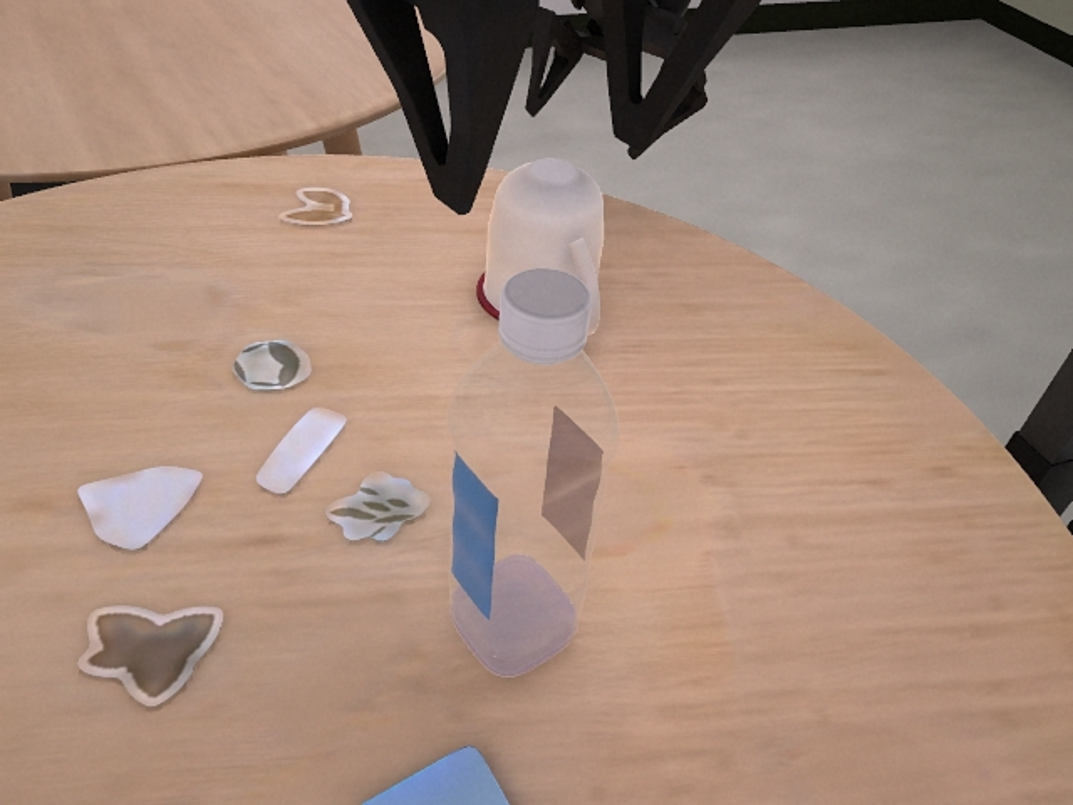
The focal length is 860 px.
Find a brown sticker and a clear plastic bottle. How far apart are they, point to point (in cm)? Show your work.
Brown sticker: pixel (146, 676), depth ≈ 41.0 cm
Clear plastic bottle: pixel (517, 433), depth ≈ 31.2 cm
Offset in the image plane ≈ 21.6 cm
Depth offset = 41.0 - 31.2 = 9.8 cm
Straight-line distance = sqrt(offset in the image plane^2 + depth offset^2) = sqrt(21.6^2 + 9.8^2) = 23.7 cm
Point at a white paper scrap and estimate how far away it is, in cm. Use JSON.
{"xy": [133, 497], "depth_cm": 48.8}
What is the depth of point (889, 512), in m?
0.53
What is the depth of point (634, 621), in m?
0.46
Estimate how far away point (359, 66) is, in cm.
95.8
